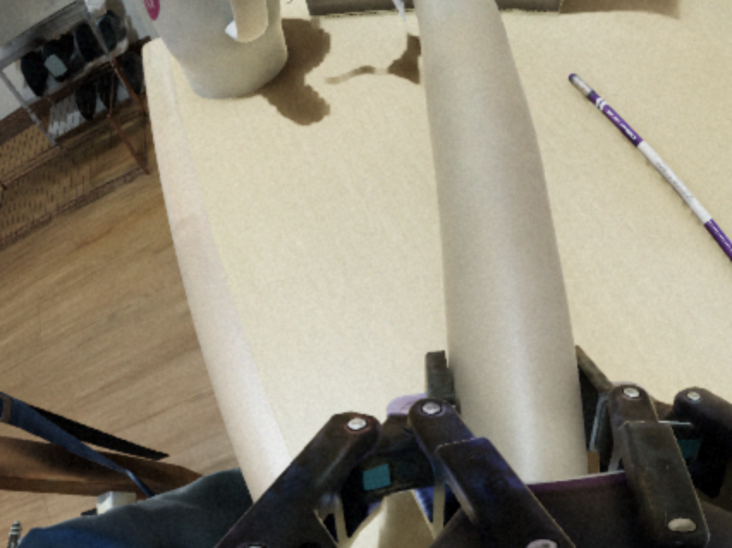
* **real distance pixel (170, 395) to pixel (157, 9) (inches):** 37.2
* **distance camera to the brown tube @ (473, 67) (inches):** 7.4
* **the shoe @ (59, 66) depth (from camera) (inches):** 47.9
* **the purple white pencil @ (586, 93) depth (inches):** 10.3
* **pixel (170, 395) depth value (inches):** 39.7
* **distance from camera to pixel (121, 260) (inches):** 47.2
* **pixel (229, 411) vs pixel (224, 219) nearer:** pixel (229, 411)
